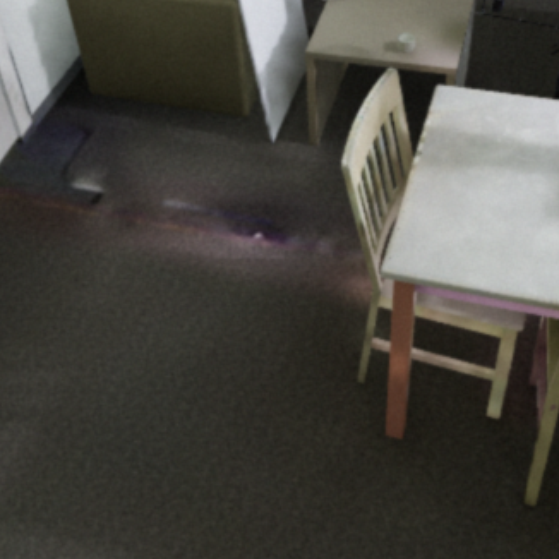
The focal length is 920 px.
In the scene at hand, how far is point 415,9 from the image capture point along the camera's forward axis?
3.45 meters

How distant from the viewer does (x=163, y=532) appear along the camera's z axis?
258.8 cm

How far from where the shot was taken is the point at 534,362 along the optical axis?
276.3 cm

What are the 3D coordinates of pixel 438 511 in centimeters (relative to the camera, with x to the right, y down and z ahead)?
(43.9, 64.2, 258.8)

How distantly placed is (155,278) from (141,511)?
2.912 feet

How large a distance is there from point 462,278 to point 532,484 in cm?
71.6

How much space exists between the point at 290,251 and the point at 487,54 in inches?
56.37

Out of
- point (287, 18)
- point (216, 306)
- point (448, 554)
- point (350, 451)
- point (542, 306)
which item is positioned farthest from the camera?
point (287, 18)

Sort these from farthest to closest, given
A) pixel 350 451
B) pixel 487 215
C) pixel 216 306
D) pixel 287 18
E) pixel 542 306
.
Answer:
pixel 287 18 > pixel 216 306 > pixel 350 451 > pixel 487 215 > pixel 542 306

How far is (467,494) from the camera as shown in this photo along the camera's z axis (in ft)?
8.59

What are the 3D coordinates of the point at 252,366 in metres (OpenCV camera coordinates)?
(-0.086, 0.276, 2.950)

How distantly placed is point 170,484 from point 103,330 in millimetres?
641

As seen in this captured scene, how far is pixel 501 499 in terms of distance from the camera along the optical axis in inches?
102.47

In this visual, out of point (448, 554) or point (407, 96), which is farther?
point (407, 96)

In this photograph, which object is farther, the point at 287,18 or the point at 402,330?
the point at 287,18

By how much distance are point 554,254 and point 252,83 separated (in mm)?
1719

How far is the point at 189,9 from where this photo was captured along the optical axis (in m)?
3.28

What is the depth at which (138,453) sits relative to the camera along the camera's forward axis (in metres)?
2.76

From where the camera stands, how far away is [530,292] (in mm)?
2116

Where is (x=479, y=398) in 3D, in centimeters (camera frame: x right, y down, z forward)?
(60.6, 36.1, 282.5)

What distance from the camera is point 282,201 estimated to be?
135.67 inches

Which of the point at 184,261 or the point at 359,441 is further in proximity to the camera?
the point at 184,261

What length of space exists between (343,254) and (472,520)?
1057 mm
